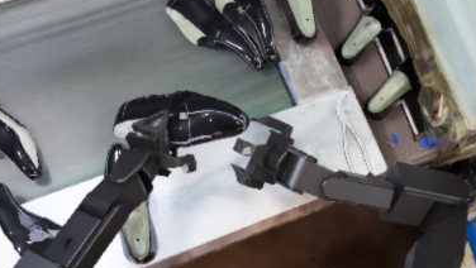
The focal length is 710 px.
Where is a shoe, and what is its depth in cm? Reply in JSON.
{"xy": [198, 12], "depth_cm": 163.5}
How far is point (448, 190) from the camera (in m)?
1.42
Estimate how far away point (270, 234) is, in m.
2.33
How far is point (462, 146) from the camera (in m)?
1.60
